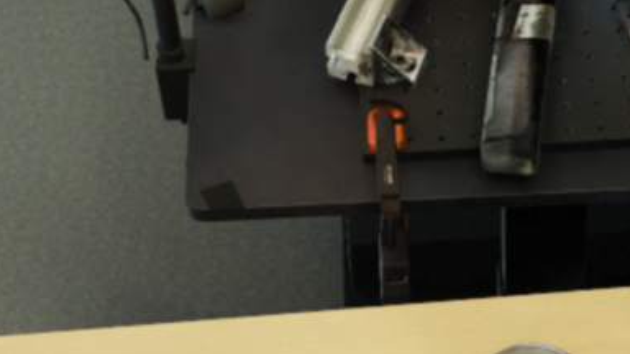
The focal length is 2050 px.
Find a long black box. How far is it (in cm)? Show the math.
Pixel: (524, 41)
Edges: (492, 64), (547, 71)
Size in pixels = sqrt((547 - 492)^2 + (71 - 64)^2) = 55 px
True size ≈ 4.4 cm
Depth = focal length * true size / size in pixels = 2050 * 4.4 / 55 = 164.0 cm
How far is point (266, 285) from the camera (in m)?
2.444
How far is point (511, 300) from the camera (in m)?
1.524
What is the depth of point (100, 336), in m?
1.526
